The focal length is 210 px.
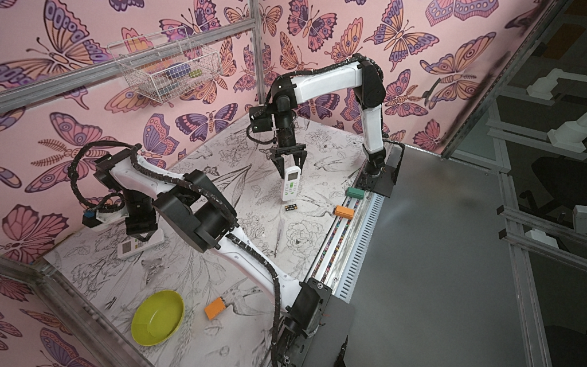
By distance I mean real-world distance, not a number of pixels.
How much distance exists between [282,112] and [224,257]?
39.1cm

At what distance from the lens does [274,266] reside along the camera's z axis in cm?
41.5

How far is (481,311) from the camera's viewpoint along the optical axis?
55.2 cm

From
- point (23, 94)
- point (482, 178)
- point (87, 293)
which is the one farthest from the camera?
point (482, 178)

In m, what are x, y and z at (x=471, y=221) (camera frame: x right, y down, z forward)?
(0.637, 0.136, 0.739)

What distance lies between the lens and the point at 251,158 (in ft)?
3.061

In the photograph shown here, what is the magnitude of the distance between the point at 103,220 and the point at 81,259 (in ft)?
0.748

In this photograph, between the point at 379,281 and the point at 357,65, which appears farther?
the point at 379,281

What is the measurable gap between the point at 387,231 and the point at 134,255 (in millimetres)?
808

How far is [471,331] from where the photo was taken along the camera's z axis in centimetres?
52.3

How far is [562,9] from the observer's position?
0.561 metres

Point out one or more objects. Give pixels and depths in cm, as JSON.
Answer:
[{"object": "white remote control", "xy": [290, 187], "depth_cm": 69.5}, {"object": "lime green bowl", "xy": [160, 317], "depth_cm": 52.2}]

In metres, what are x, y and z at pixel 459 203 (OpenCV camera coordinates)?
(0.636, 0.076, 0.792)

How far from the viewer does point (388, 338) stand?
1.665 ft

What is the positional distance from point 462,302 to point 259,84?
4.231 feet

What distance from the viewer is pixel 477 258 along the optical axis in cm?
64.8

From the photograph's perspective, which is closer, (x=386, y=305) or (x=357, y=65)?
(x=357, y=65)

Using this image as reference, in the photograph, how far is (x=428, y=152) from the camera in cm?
100.6
